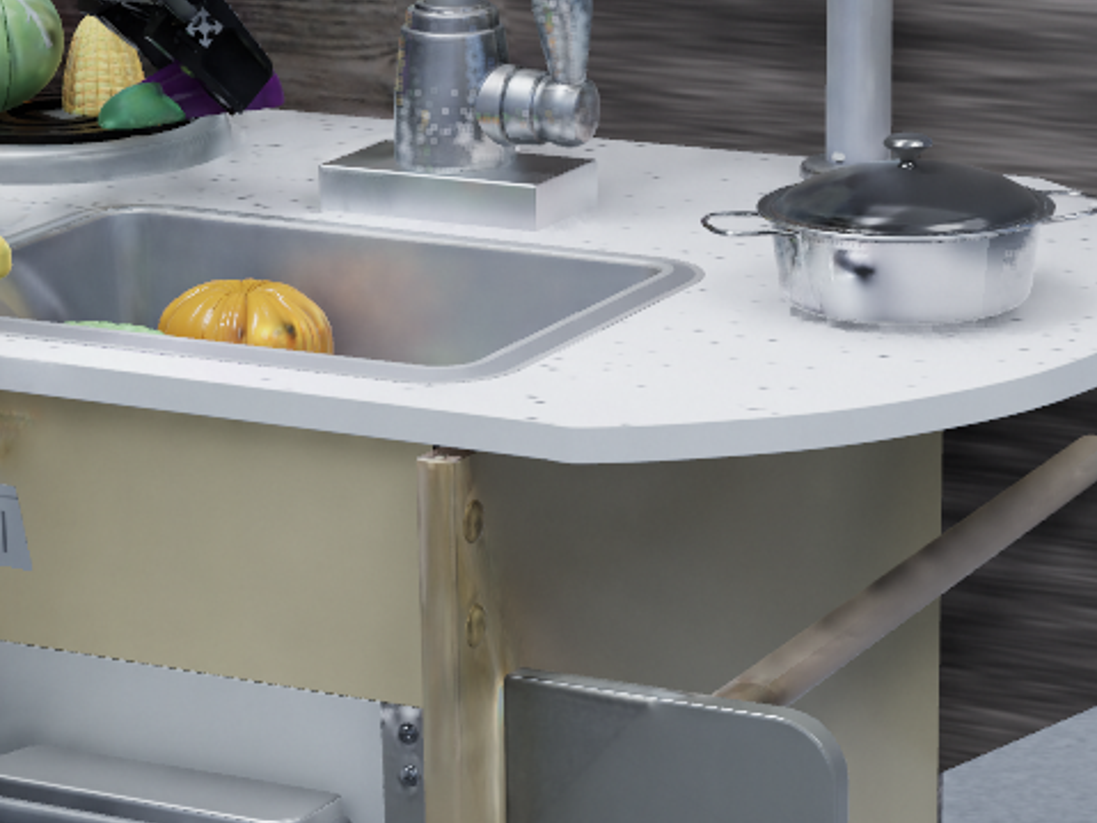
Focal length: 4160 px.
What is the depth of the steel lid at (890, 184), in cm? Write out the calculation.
Real span ≈ 7.4 cm
Edges: (797, 184), (1021, 184)
Span in pixels = 1021 - 797 = 224 px
Distance from the camera = focal length · real span / span in pixels = 4160 · 7.4 / 224 = 137.4 cm
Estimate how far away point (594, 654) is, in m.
1.37
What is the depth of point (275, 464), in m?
1.31
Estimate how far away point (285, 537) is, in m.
1.31
